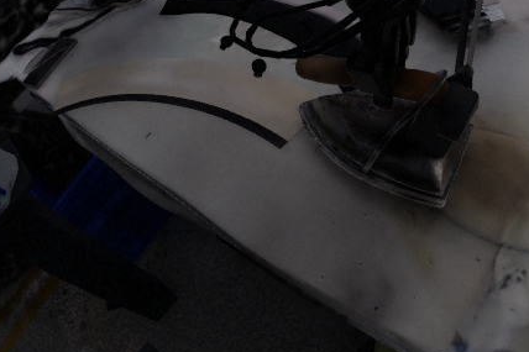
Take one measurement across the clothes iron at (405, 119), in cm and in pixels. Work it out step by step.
True span ≈ 18.8 cm
Opposite edges: (330, 95), (469, 141)
Apparent span = √((469 − 330)² + (141 − 95)²) = 146 px
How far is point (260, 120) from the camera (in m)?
0.610
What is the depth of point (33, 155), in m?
1.324
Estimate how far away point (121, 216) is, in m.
1.299
